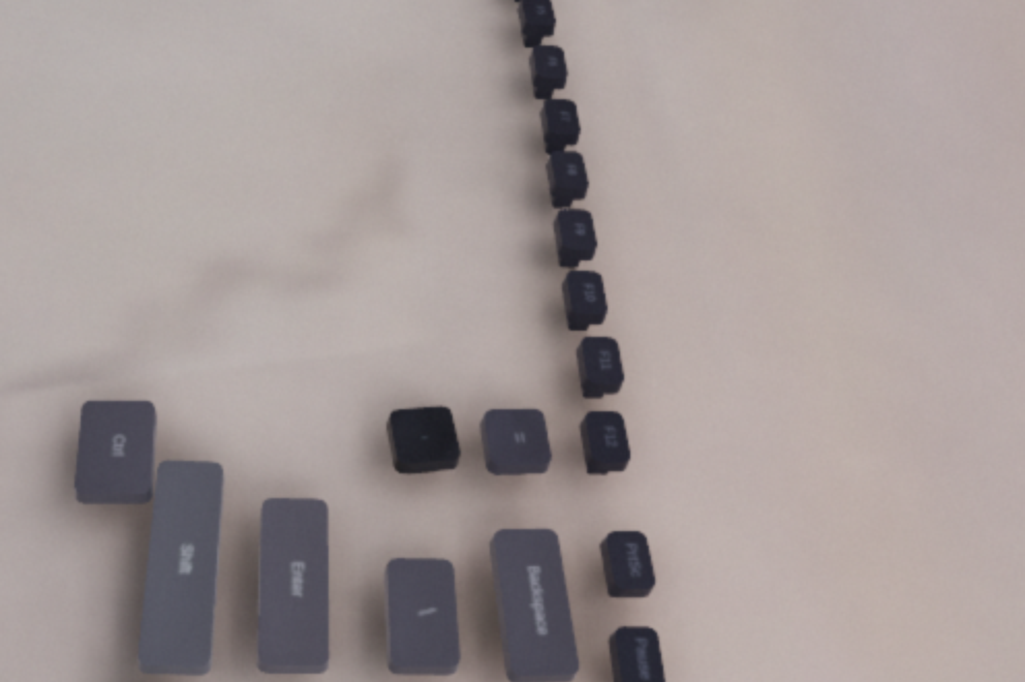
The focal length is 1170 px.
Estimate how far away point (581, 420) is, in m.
0.29
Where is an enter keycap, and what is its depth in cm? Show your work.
Pixel: (280, 641)
Edge pixels: (292, 498), (292, 673)
Apparent size = 673 - 498 = 175 px
Physical size ≈ 4.0 cm
Depth = focal length × physical size / apparent size = 1170 × 4.0 / 175 = 26.7 cm
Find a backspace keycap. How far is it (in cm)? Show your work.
Pixel: (532, 627)
Edge pixels: (498, 610), (568, 601)
Apparent size = √((568 - 498)² + (610 - 601)²) = 71 px
Physical size ≈ 1.6 cm
Depth = focal length × physical size / apparent size = 1170 × 1.6 / 71 = 26.4 cm
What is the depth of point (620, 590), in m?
0.26
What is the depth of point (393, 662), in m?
0.25
